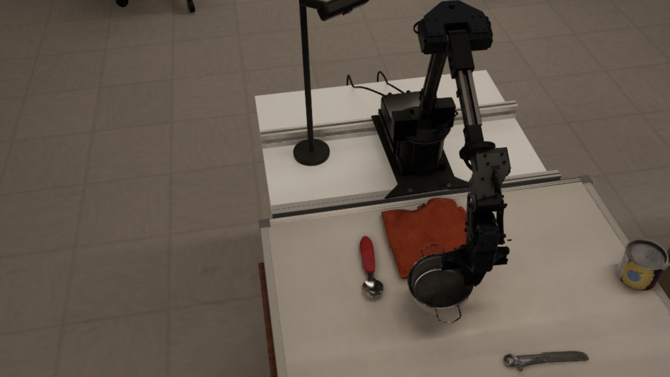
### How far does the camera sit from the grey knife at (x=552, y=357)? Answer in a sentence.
Seen from the camera, the grey knife at (x=552, y=357) lies at a depth of 97.3 cm.

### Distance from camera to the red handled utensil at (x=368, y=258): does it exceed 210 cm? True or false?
false

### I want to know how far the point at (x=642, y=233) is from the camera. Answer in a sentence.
The estimated depth of the point at (x=642, y=233) from the camera is 212.7 cm.

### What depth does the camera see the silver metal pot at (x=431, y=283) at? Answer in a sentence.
The camera sees the silver metal pot at (x=431, y=283) at a depth of 102.3 cm.

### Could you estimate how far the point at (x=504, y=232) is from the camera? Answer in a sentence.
The depth of the point at (x=504, y=232) is 115.7 cm.

